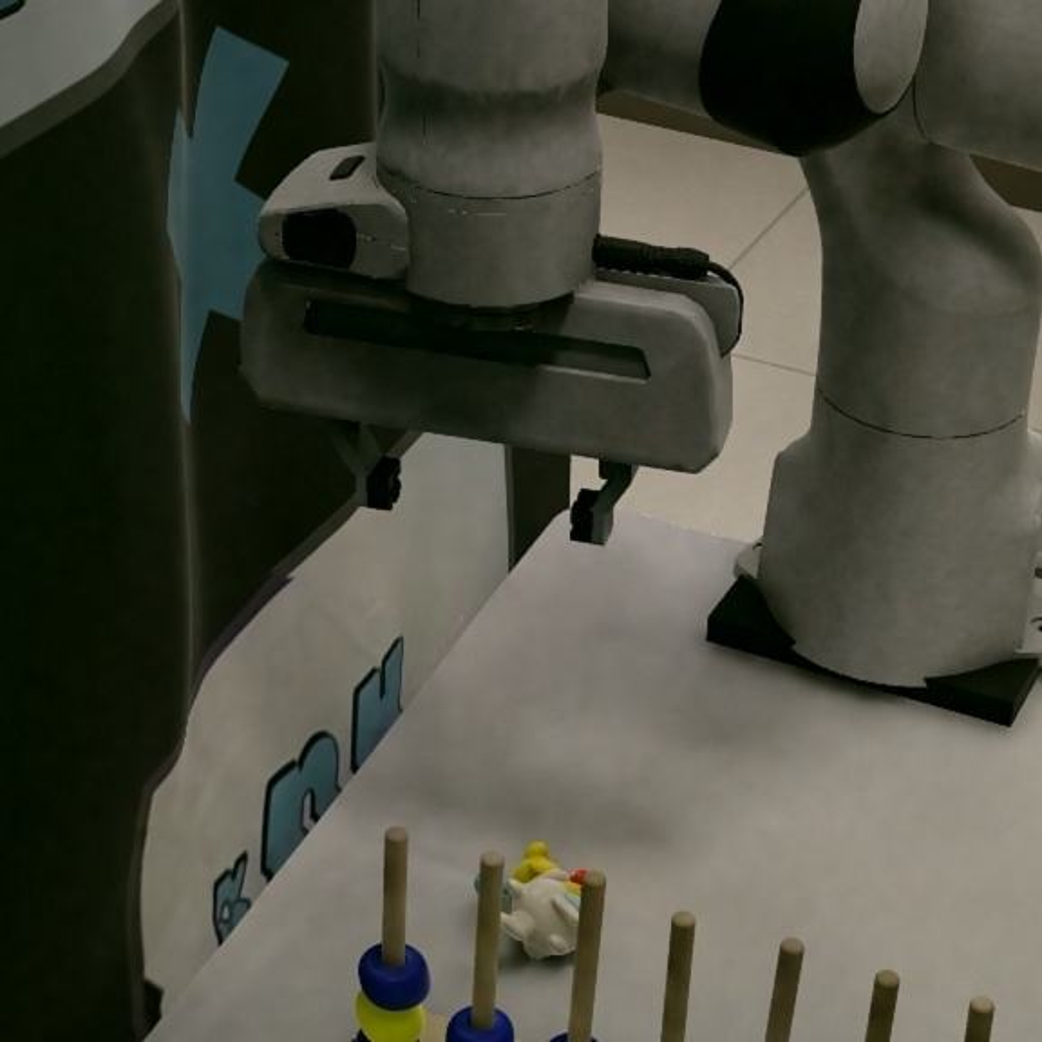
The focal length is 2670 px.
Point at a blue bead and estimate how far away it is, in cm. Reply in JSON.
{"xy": [415, 972], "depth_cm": 109.1}
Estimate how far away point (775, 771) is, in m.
1.336
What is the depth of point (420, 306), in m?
1.050
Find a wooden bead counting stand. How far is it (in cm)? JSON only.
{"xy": [494, 892], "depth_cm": 105.0}
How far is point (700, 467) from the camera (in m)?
1.069
